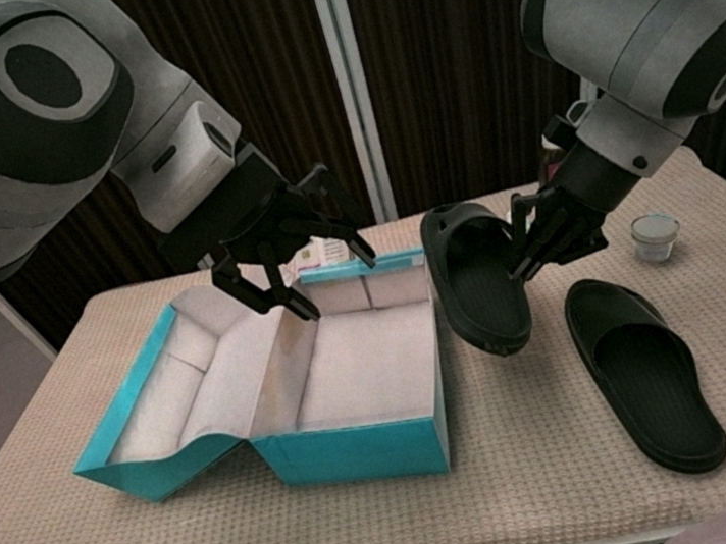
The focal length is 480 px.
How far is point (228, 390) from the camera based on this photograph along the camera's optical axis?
67.9 centimetres

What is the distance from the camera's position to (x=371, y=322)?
79.2 cm

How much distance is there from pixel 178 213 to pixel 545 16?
1.084ft

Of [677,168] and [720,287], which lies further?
[677,168]

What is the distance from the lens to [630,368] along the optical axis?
1.913ft

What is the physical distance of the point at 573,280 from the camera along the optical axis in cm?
75.0

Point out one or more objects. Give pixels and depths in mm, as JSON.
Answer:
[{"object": "open shoebox", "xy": [386, 382], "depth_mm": 683}, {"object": "small lidded cup", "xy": [645, 257], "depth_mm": 730}, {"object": "dark sandal", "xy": [466, 243], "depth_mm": 651}]

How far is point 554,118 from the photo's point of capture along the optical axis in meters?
0.546

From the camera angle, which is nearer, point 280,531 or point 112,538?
point 280,531

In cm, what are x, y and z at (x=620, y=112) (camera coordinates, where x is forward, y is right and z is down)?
(44.6, 24.2, -15.0)

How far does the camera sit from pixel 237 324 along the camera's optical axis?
842 mm

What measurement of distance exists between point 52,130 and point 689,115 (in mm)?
433

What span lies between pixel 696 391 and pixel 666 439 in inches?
3.02

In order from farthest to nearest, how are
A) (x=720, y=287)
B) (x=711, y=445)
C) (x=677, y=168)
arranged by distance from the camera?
(x=677, y=168) → (x=720, y=287) → (x=711, y=445)

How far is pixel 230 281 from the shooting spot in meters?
0.407

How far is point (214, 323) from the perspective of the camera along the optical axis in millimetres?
851

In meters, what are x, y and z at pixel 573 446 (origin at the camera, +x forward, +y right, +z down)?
(0.541, 0.242, 0.201)

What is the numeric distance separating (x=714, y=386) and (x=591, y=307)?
15.9 centimetres
